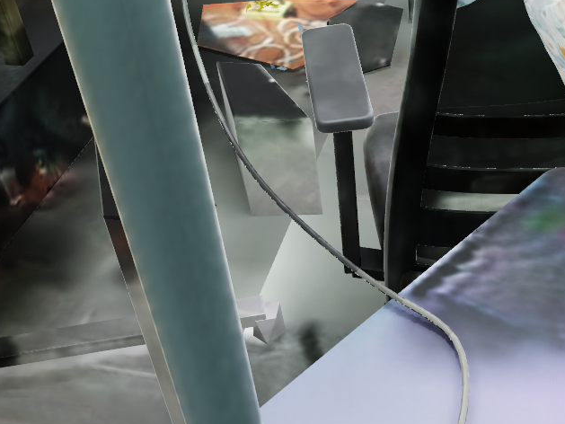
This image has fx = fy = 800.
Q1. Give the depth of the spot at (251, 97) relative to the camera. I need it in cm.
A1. 205 centimetres.

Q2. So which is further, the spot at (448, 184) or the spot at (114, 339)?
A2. Looks like the spot at (114, 339).

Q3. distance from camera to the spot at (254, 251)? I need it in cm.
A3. Approximately 205 centimetres.

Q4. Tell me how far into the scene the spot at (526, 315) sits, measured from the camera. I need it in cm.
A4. Its depth is about 52 centimetres.

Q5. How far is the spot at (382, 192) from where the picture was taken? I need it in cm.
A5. Somewhere near 118 centimetres.

